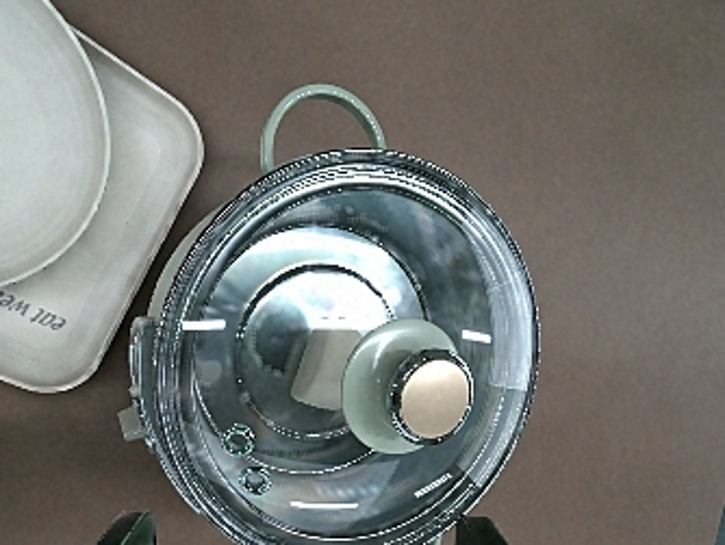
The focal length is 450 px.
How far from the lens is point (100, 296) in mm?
306

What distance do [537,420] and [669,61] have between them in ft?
1.344

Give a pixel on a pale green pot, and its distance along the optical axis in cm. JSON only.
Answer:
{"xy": [148, 359], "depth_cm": 21.7}

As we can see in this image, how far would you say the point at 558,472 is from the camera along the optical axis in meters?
0.510

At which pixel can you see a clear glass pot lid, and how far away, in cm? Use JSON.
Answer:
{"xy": [406, 335], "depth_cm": 22.5}

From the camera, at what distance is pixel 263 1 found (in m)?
0.376

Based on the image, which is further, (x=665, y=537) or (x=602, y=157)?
(x=665, y=537)

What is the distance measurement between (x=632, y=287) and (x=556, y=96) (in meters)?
0.231

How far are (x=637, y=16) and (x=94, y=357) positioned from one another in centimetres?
61.0

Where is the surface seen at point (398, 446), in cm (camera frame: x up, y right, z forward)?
(-9.2, 1.8, 22.1)

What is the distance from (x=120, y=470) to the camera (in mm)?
304

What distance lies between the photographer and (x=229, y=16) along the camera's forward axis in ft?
1.194

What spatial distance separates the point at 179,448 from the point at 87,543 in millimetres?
186

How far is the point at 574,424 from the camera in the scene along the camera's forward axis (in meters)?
0.520

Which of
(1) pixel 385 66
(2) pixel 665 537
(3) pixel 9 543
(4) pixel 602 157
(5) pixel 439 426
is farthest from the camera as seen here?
(2) pixel 665 537

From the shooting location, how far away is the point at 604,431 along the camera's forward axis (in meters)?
0.543

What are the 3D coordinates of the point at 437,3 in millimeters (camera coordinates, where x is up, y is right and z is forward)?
(212, 57, 446)

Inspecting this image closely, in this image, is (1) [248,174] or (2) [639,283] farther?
(2) [639,283]

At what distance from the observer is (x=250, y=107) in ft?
1.205
